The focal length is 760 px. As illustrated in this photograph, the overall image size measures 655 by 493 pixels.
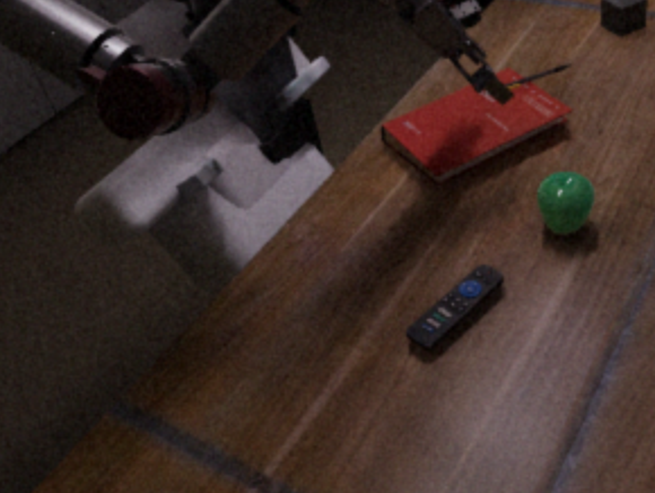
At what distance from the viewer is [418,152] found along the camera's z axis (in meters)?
1.082

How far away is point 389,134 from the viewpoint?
1.149 metres

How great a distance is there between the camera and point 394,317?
0.921 m

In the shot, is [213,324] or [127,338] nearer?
[213,324]

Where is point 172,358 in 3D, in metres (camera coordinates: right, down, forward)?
(-0.186, 0.134, 0.946)

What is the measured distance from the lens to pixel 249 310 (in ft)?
3.207

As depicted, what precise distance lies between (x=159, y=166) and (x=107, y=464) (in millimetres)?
552

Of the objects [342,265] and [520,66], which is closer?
[342,265]

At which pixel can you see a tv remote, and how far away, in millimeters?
(439, 322), 878 millimeters

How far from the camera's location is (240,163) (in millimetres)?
1353

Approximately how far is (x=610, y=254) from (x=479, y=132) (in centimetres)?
27.2

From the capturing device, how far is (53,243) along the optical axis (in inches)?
102.26

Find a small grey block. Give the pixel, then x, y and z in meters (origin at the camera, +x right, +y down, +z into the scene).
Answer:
(615, 16), at (0.491, -0.390, 1.254)

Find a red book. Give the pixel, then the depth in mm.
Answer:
[443, 123], 1121 mm

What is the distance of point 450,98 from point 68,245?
5.794ft

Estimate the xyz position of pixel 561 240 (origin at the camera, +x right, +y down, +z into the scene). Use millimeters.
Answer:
(297, -7, 956)

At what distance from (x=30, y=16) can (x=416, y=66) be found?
2313 mm

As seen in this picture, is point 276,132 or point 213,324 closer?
point 213,324

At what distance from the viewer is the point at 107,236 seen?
1.295 m

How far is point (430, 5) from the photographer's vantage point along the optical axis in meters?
0.874
